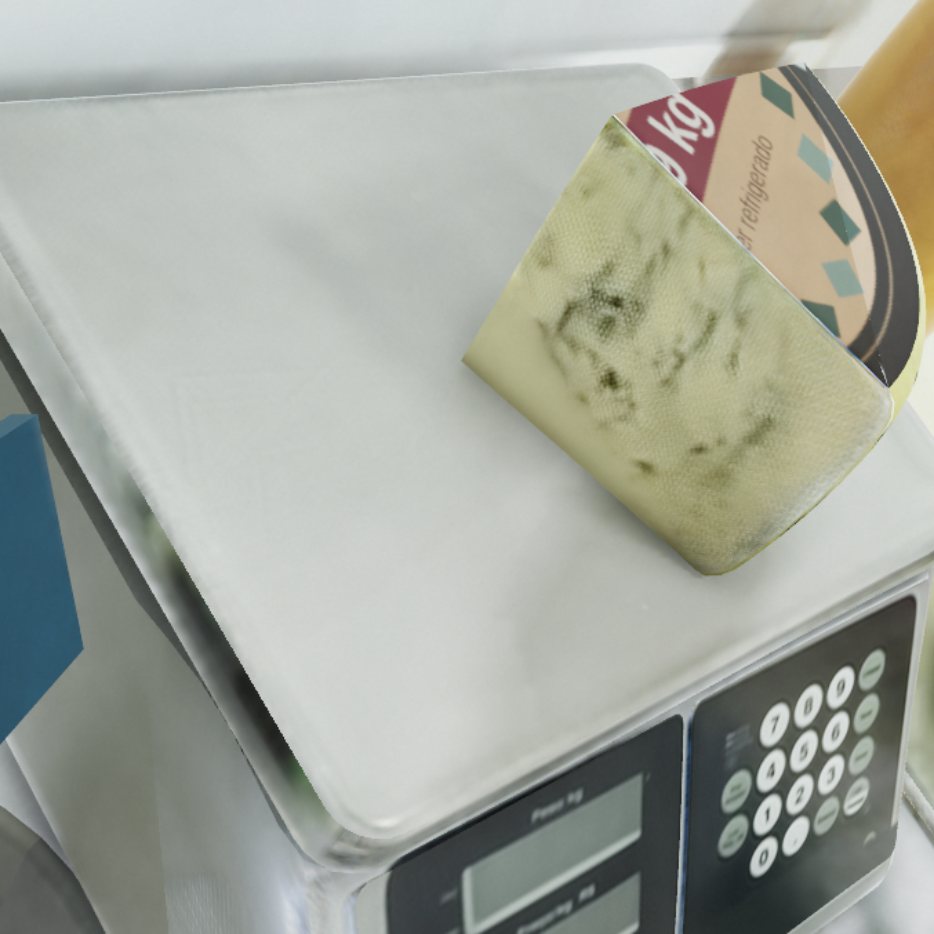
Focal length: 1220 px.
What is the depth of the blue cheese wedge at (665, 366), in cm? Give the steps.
Actual size ≈ 10.3 cm
Opposite edges: (535, 236), (808, 508)
Apparent size = sqrt((808 - 535)^2 + (508 - 236)^2) = 385 px
Depth = focal length * actual size / apparent size = 1220 * 10.3 / 385 = 32.6 cm
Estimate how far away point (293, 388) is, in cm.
32.7
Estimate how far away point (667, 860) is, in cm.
39.8
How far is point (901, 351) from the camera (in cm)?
30.4
